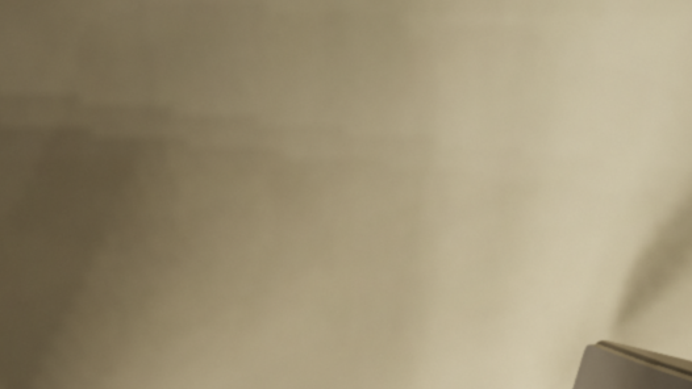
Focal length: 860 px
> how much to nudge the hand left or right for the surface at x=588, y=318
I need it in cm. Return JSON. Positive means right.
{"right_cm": 3.9}
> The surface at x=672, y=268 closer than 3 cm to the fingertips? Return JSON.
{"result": false}
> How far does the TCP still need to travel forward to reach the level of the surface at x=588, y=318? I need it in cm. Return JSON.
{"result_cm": 0.6}
